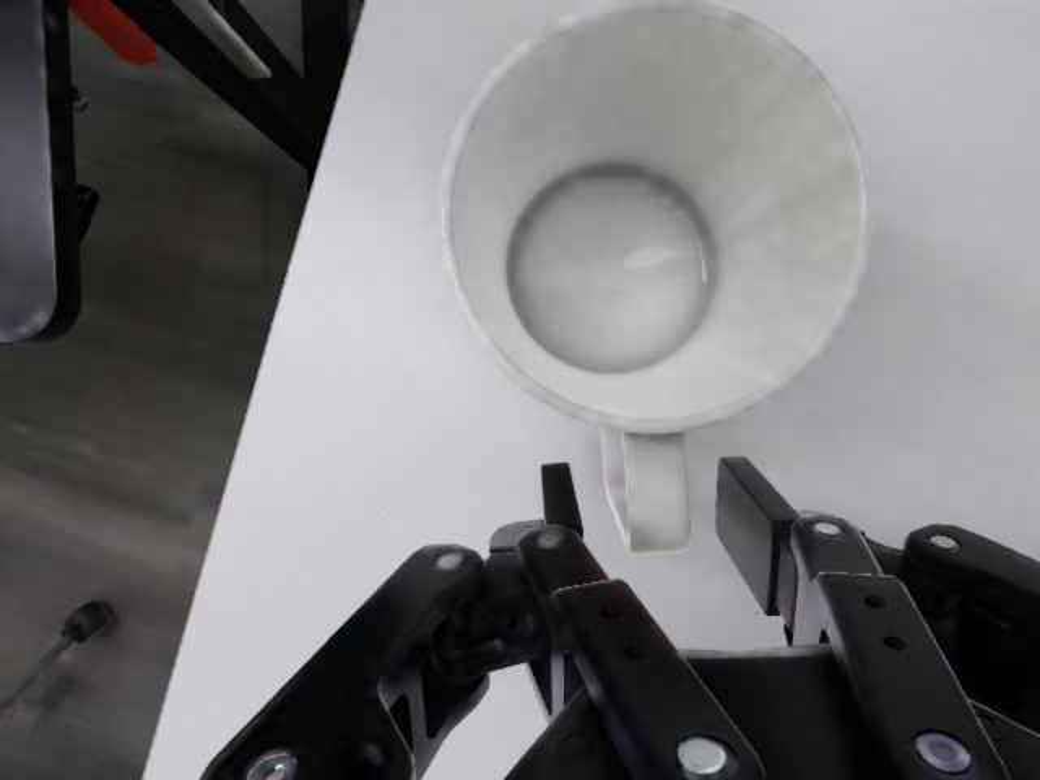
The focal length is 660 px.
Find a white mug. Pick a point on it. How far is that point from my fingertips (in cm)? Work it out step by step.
Where the fingertips would meet: at (641, 492), depth ~ 17.2 cm
White mug: at (719, 199), depth ~ 20.3 cm
Ahead = object depth - fingertip depth = 20.3 - 17.2 = 3.1 cm
Right of the fingertips ~ 3.0 cm
Down from the fingertips ~ -8.5 cm
Straight-line distance = sqrt(ahead**2 + right**2 + down**2) = sqrt(3.1**2 + 3.0**2 + (-8.5)**2) = 9.5 cm
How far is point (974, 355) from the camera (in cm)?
23.4
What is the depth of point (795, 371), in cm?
14.4
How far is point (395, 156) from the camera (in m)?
0.234
